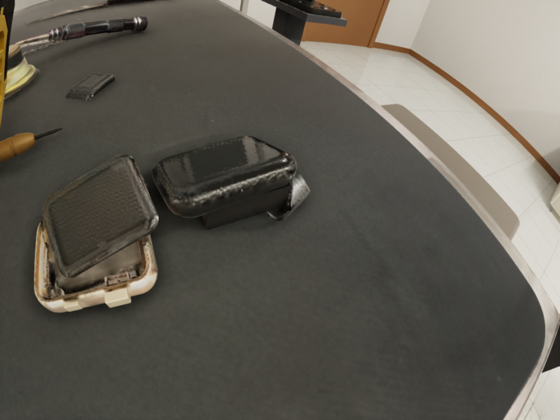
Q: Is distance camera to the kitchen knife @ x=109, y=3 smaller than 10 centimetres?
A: no
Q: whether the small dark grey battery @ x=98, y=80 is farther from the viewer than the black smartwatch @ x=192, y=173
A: yes
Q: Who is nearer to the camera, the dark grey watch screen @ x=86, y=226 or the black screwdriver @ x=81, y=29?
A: the dark grey watch screen
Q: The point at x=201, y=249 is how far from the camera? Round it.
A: 9 centimetres
